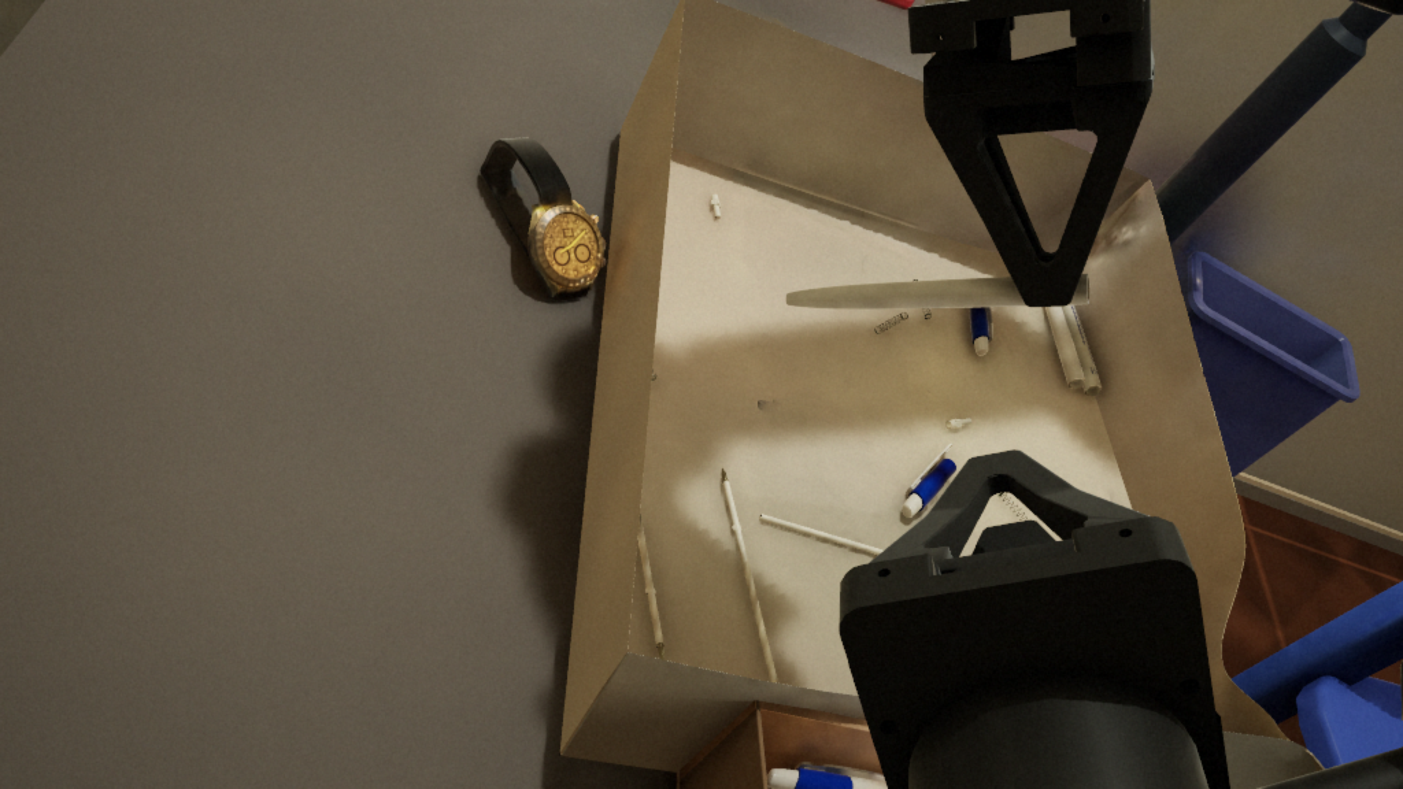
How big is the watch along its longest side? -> About 3.4 inches
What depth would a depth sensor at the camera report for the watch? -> About 23.6 inches
